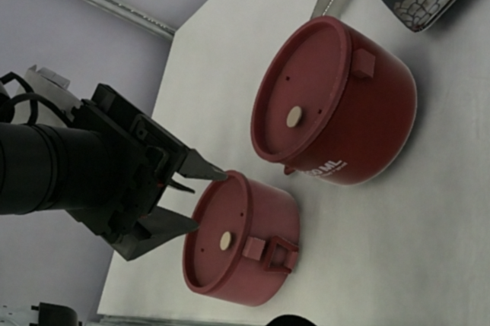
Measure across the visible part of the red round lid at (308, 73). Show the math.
True span ≈ 14.3 cm
Edges: (265, 160), (336, 18)
Span in pixels = √((336 − 265)² + (160 − 18)²) = 159 px
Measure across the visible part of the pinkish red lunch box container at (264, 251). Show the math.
True span ≈ 13.8 cm
Edges: (238, 303), (283, 190)
Span in pixels = √((283 − 238)² + (303 − 190)²) = 122 px
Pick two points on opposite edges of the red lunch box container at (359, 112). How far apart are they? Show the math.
True span ≈ 13.3 cm
Edges: (329, 182), (387, 51)
Span in pixels = √((387 − 329)² + (182 − 51)²) = 143 px
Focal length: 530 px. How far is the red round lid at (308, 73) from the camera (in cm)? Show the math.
Depth = focal length × true span ÷ span in pixels = 530 × 14.3 ÷ 159 = 47.7 cm
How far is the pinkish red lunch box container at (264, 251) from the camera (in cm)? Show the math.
Depth = focal length × true span ÷ span in pixels = 530 × 13.8 ÷ 122 = 60.0 cm
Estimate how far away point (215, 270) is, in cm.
59.3
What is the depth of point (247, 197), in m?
0.561
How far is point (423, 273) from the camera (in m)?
0.428
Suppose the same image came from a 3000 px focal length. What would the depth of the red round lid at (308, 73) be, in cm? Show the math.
Depth = focal length × true span ÷ span in pixels = 3000 × 14.3 ÷ 159 = 269.8 cm
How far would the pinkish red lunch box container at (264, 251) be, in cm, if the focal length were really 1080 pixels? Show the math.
Depth = focal length × true span ÷ span in pixels = 1080 × 13.8 ÷ 122 = 122.2 cm
